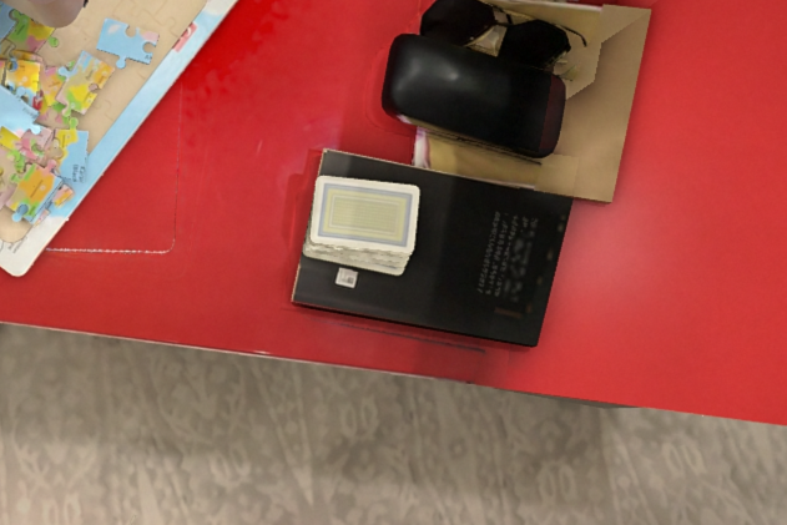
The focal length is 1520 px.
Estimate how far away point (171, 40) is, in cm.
133.8
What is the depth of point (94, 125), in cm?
133.2
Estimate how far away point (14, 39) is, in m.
1.333
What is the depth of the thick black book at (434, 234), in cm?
132.6
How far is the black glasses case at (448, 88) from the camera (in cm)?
129.7
